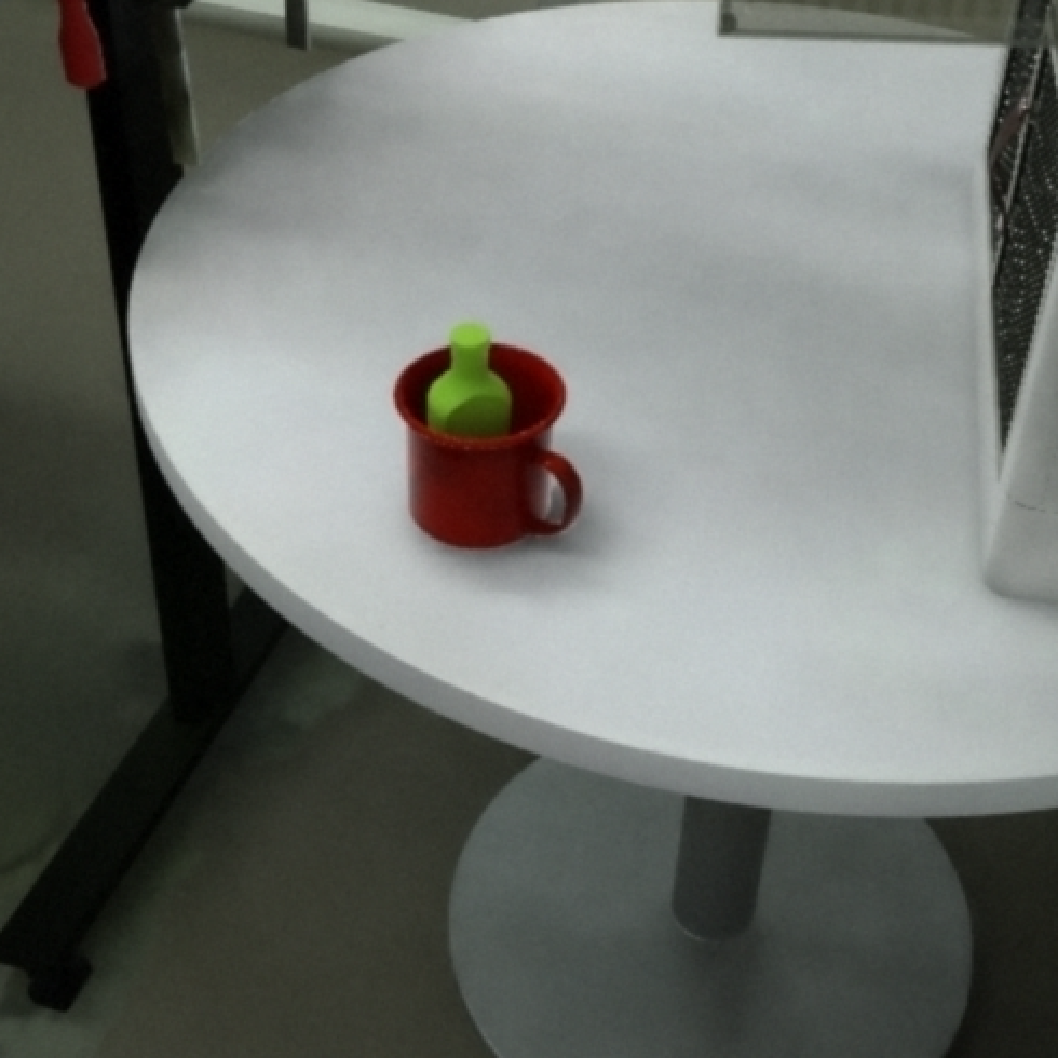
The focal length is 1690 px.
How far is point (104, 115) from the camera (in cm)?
126.9
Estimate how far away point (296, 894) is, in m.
1.59
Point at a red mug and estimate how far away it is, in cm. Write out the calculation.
Pixel: (499, 484)
Edges: (406, 456), (552, 436)
Span in the image = sqrt((552 - 406)**2 + (456 - 436)**2) = 147 px
True span ~ 8.0 cm
Depth = focal length * true span / span in the image = 1690 * 8.0 / 147 = 92.0 cm
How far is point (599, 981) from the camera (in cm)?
153.1
